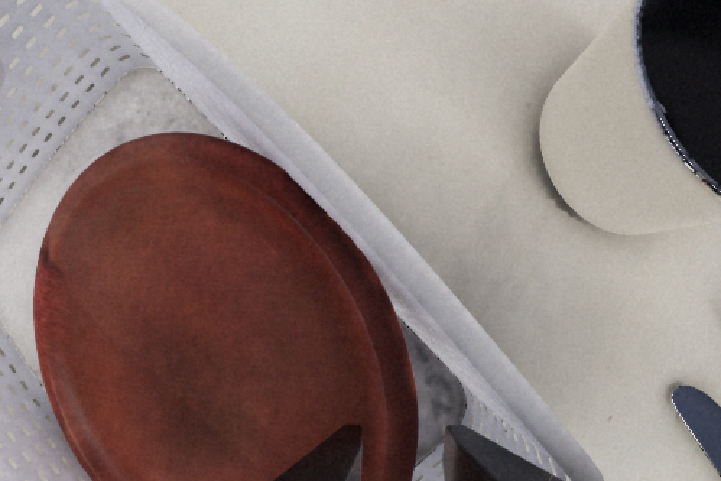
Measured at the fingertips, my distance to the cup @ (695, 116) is six inches.
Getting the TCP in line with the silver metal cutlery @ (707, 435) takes five inches right and one inch down.
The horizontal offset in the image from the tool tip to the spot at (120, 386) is four inches left.
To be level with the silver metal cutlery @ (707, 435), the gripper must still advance two inches.
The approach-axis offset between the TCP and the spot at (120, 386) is two inches.
